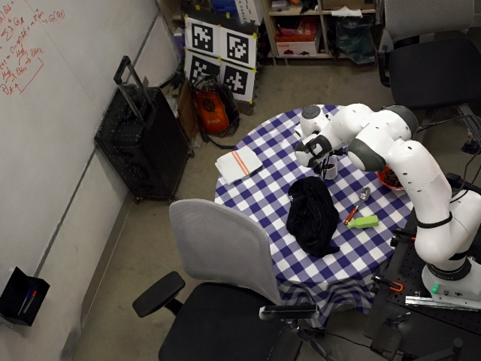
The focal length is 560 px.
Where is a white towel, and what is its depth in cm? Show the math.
Position in the image: (235, 160)
Edge pixels: (221, 173), (256, 155)
Apparent span = √((256 − 221)² + (173 − 155)²) = 39 px
Physical span ≈ 18.2 cm
Distance from the camera = focal length × physical span / apparent span = 560 × 18.2 / 39 = 261.3 cm
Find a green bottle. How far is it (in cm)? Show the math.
Position in the image: (370, 223)
Edge pixels: (348, 224), (378, 220)
Apparent span = √((378 − 348)² + (224 − 220)²) = 30 px
Physical span ≈ 11.8 cm
Distance from the camera = focal length × physical span / apparent span = 560 × 11.8 / 30 = 220.3 cm
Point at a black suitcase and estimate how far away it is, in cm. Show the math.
Position in the image: (149, 157)
Edge pixels: (106, 158), (173, 112)
Apparent span = √((173 − 106)² + (158 − 112)²) = 81 px
Physical span ≈ 47.8 cm
Distance from the camera = focal length × physical span / apparent span = 560 × 47.8 / 81 = 330.5 cm
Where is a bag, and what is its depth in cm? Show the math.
Position in the image: (217, 95)
Edge pixels: (200, 118), (236, 104)
Apparent span = √((236 − 200)² + (118 − 104)²) = 39 px
Physical span ≈ 25.6 cm
Distance from the camera = focal length × physical span / apparent span = 560 × 25.6 / 39 = 367.6 cm
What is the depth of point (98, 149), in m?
3.173
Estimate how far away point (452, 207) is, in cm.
158.8
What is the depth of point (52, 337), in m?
2.897
